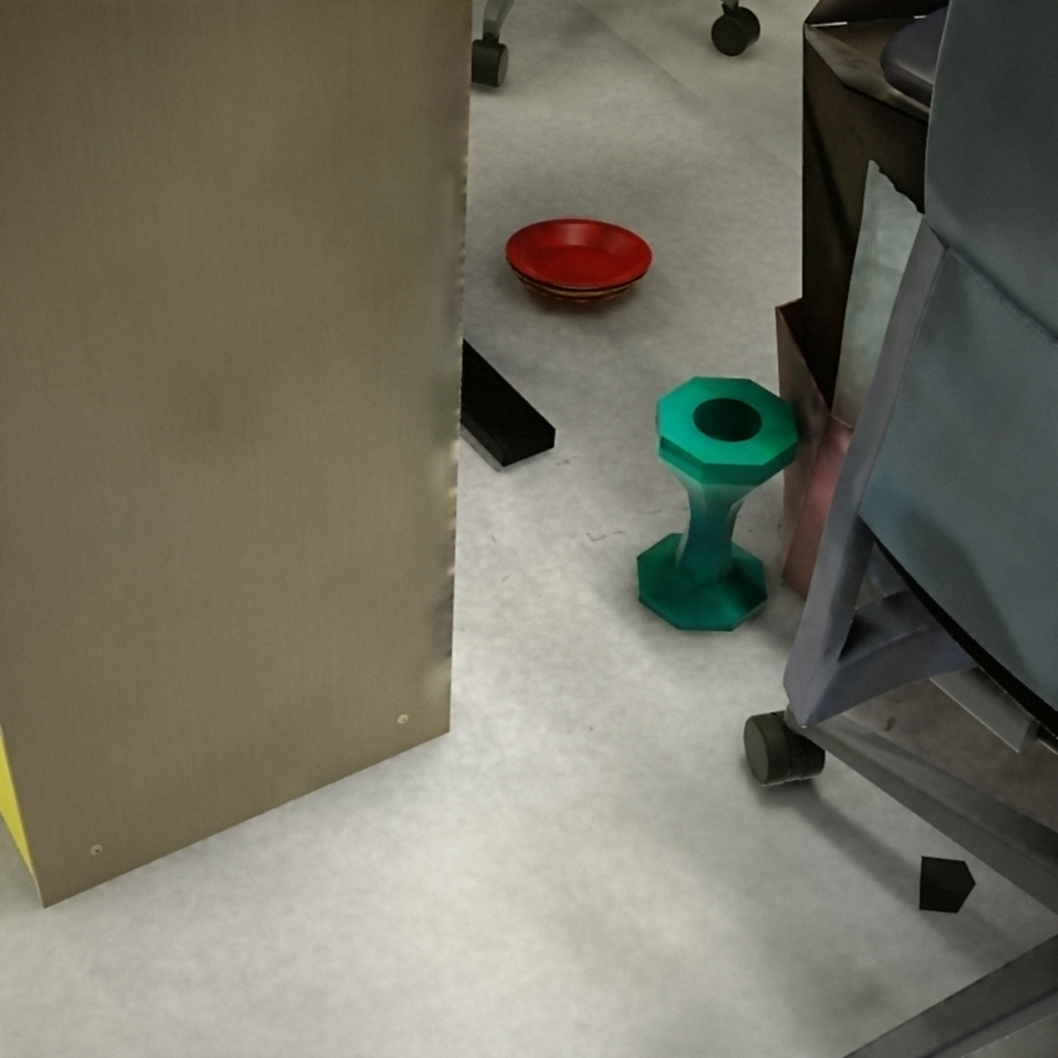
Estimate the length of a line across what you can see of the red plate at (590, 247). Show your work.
Physical size ≈ 17.6 cm
Opposite edges: (506, 254), (651, 254)
Size in pixels = 651 - 506 = 145 px
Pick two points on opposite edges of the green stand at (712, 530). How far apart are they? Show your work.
Physical size ≈ 24.7 cm
Opposite edges: (699, 630), (733, 378)
Size in pixels = sqrt((733 - 699)^2 + (630 - 378)^2) = 254 px
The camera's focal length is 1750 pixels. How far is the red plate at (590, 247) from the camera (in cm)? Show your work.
Depth = focal length * physical size / size in pixels = 1750 * 17.6 / 145 = 212.4 cm
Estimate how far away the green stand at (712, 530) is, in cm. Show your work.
Depth = focal length * physical size / size in pixels = 1750 * 24.7 / 254 = 170.2 cm
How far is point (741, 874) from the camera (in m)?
1.495
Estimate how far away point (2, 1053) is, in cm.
133.8
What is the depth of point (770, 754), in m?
1.524
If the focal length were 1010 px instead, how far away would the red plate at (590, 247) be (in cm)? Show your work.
Depth = focal length * physical size / size in pixels = 1010 * 17.6 / 145 = 122.6 cm
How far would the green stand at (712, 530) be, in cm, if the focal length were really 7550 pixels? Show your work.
Depth = focal length * physical size / size in pixels = 7550 * 24.7 / 254 = 734.2 cm
